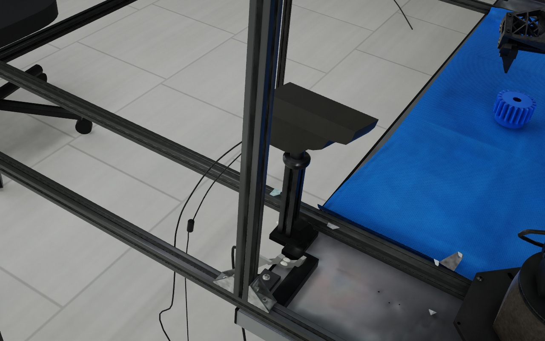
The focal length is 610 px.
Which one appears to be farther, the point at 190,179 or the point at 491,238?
the point at 190,179

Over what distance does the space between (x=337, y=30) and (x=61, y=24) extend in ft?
6.26

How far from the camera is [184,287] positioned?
165.9cm

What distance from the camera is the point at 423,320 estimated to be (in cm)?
73.0

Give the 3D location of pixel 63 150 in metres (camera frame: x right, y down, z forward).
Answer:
(-0.715, -0.069, 2.070)

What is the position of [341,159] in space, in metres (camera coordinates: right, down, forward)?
(0.244, -0.039, 2.149)

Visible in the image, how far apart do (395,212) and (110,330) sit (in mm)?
953

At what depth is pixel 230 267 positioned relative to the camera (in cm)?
172.9

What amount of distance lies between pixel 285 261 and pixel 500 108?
51.8cm

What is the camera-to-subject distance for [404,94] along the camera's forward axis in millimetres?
2517

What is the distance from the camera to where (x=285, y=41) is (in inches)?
77.66

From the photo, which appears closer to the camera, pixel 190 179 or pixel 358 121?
pixel 358 121

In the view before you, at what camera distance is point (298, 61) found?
2.66 metres

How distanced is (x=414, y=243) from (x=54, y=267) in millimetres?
1182

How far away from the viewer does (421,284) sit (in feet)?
2.54

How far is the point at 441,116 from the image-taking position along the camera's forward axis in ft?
3.52

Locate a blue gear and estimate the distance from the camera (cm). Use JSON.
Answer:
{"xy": [517, 105], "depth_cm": 103.4}

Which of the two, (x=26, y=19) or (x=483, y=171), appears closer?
(x=483, y=171)
